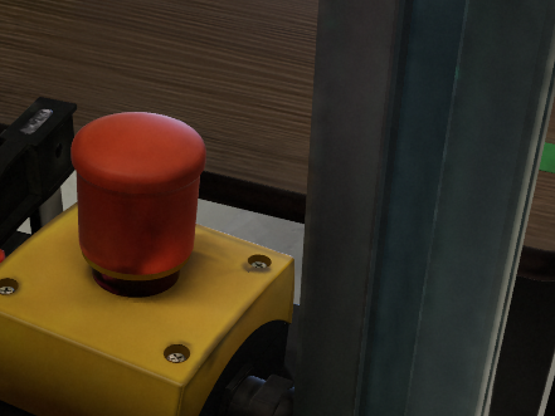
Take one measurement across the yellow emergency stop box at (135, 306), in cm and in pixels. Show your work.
True size ≈ 9.6 cm
Endpoints: (11, 253), (280, 370)
Size in pixels = √((280 - 11)² + (370 - 253)²) = 293 px
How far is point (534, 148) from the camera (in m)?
0.155
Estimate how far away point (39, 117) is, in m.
0.435
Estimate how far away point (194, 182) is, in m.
0.322
